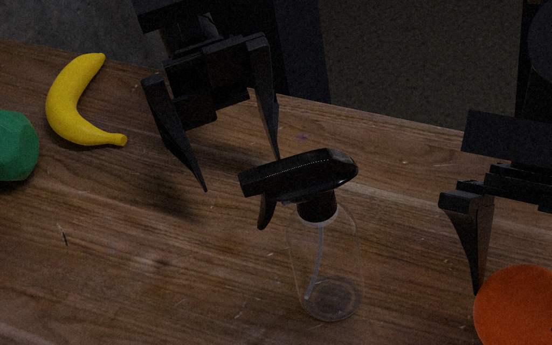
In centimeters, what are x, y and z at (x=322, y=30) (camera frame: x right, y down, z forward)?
(14.2, -43.7, 251.8)

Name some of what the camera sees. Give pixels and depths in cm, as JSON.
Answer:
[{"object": "yellow toy banana", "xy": [57, 102], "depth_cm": 95.2}, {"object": "clear bottle", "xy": [321, 247], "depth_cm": 65.3}, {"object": "black spray nozzle", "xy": [316, 172], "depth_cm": 62.0}]

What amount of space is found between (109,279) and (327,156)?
0.970ft

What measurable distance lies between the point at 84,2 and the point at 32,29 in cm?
15.7

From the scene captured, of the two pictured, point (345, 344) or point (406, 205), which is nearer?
point (345, 344)

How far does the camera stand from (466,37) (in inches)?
93.99

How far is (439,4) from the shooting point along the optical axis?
2.52 m

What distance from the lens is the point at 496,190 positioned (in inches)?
20.73

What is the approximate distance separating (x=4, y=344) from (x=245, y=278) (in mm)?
232

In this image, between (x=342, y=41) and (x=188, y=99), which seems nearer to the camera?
(x=188, y=99)

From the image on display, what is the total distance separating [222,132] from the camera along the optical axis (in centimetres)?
92.8

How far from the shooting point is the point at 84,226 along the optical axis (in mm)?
856

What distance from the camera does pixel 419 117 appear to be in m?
2.18

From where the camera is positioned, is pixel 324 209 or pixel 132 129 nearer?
pixel 324 209

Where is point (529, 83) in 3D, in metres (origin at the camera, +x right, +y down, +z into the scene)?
(0.170, -0.060, 0.550)

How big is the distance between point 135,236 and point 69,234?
0.07 meters

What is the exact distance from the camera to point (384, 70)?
2336 millimetres

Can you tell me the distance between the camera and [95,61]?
102.5cm
